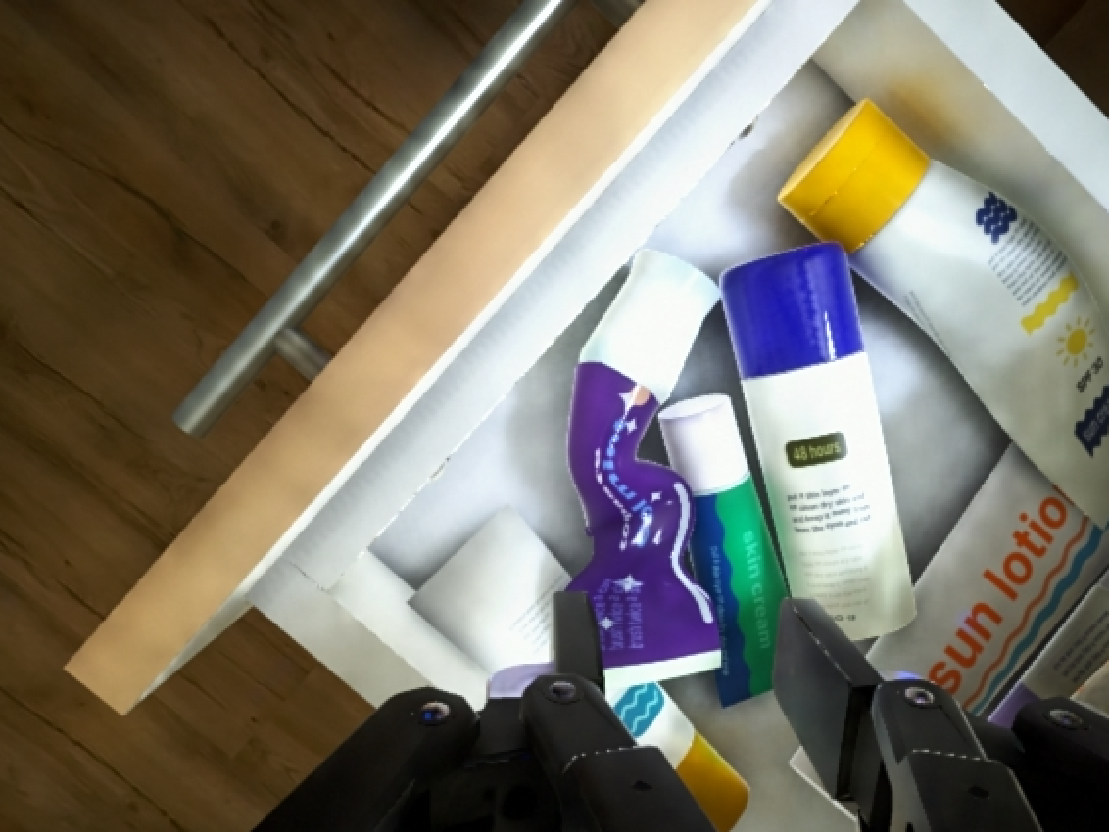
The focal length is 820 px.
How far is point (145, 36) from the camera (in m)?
0.922
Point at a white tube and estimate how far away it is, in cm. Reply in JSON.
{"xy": [972, 255], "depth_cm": 23.6}
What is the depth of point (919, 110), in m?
0.238
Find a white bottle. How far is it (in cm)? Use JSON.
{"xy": [851, 480], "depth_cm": 23.8}
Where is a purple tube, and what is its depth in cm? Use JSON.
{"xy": [624, 527], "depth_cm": 24.5}
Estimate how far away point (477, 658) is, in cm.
26.0
